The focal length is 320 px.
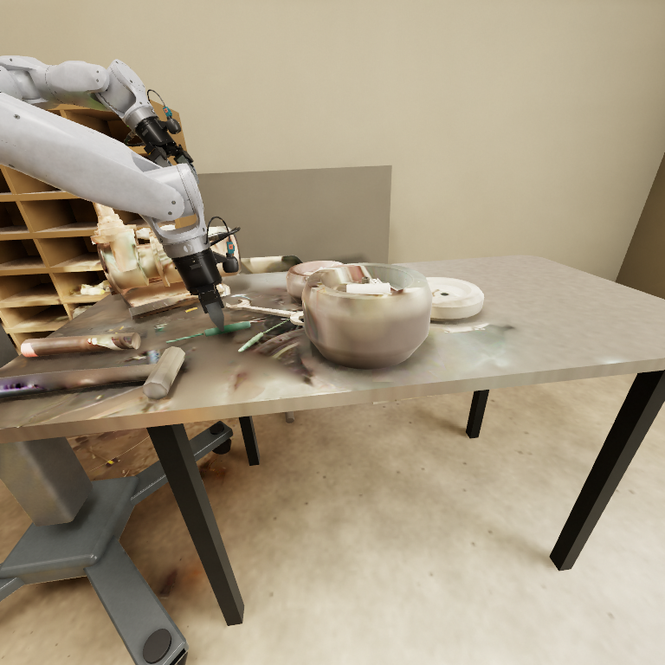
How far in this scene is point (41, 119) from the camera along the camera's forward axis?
0.39m

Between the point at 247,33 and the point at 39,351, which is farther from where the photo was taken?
the point at 247,33

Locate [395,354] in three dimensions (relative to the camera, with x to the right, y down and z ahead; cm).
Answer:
(9.7, 3.4, 49.0)

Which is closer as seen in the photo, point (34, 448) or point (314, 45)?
point (34, 448)

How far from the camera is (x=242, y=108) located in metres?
1.80

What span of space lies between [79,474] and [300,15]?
7.439ft

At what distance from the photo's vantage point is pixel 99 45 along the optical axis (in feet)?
5.31

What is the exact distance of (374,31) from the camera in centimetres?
172.0

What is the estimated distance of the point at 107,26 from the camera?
1590mm

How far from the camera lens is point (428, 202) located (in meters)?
2.16

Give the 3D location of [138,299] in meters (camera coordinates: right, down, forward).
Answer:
(-0.489, -0.084, 0.803)

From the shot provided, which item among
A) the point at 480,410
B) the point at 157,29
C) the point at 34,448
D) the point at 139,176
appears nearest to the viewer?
the point at 139,176

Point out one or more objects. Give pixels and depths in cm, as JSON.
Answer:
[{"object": "spanner", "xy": [242, 305], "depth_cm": 77.5}, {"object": "motor housing", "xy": [335, 309], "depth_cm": 46.8}, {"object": "brown pipe", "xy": [41, 345], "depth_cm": 58.6}, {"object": "hammer", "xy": [158, 386], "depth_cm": 46.1}]

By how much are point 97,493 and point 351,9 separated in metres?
2.47

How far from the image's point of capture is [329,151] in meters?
1.95

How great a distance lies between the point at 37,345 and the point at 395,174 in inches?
80.21

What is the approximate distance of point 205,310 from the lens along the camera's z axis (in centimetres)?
58.4

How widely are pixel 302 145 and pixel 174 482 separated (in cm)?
194.1
